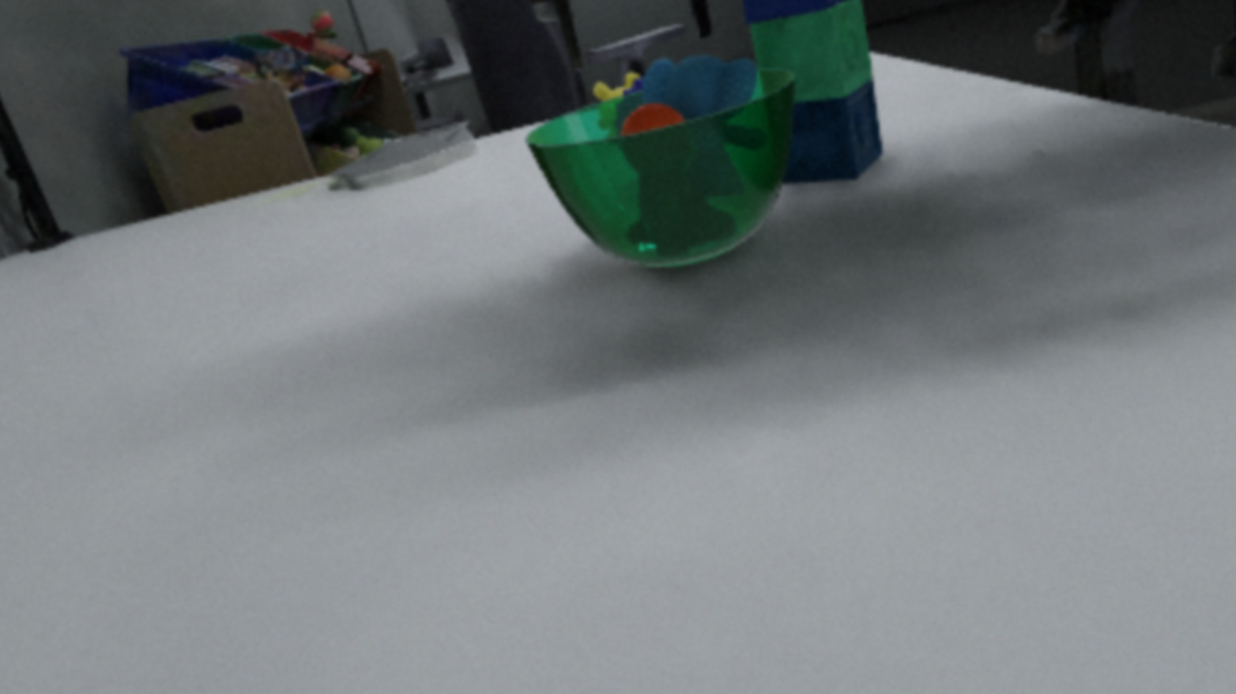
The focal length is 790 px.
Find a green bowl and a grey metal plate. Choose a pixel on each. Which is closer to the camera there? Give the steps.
Green bowl: at (649, 178), depth ≈ 37.9 cm
Grey metal plate: at (379, 172), depth ≈ 91.1 cm
Depths: 37.9 < 91.1
Closer: green bowl
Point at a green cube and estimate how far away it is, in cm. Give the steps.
Position in the image: (839, 58)
Edges: (804, 14), (826, 97)
Size in the image = √((826 - 804)² + (97 - 14)²) = 86 px
True size ≈ 5.3 cm
Distance = focal length × true size / size in the image = 790 × 5.3 / 86 = 48.7 cm
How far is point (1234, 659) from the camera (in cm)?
15.5
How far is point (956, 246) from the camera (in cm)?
37.1
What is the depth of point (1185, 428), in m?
0.22
